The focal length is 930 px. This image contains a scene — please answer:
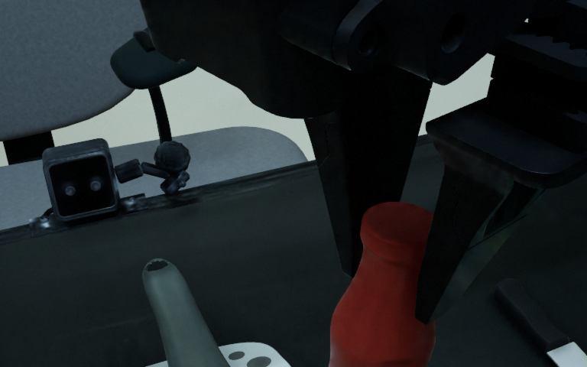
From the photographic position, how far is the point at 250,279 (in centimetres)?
57.9

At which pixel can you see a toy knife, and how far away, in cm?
(553, 347), 50.6 cm

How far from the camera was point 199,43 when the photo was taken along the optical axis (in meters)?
0.161

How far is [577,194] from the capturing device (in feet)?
2.055

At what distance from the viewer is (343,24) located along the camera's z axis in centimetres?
13.4

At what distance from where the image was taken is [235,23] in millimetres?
148

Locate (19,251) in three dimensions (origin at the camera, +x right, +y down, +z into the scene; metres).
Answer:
(-0.182, 0.045, 0.616)

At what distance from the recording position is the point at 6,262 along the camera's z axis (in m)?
0.609

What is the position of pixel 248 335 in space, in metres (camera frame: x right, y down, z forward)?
(-0.026, 0.088, 0.540)

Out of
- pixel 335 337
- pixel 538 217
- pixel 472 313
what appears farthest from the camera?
pixel 538 217

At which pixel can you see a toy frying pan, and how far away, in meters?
[176,323], 0.458 meters

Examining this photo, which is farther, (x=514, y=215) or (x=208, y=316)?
(x=208, y=316)

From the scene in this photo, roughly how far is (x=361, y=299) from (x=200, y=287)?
1.111 ft

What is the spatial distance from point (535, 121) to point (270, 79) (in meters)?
0.067

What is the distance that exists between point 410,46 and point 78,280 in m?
0.486

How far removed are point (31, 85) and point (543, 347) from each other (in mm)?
893

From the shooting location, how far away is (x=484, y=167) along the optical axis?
0.626 feet

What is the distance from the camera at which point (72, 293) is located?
0.580 m

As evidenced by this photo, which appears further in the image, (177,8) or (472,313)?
(472,313)
